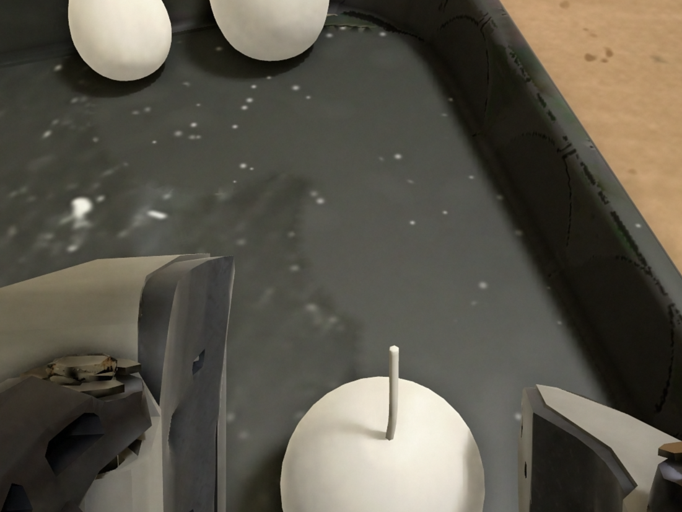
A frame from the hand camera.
(1) Work out how far the spot at column 22, row 243 is from the camera's viewpoint. Use mm.
Solution: About 156 mm
(2) distance from the spot at column 655, row 273 to the round white candle located at column 393, row 447? Use mm.
Solution: About 65 mm
(3) Is it the spot at column 286, row 402 or the round white candle located at column 393, row 447 that's farther from the camera?
Solution: The spot at column 286, row 402
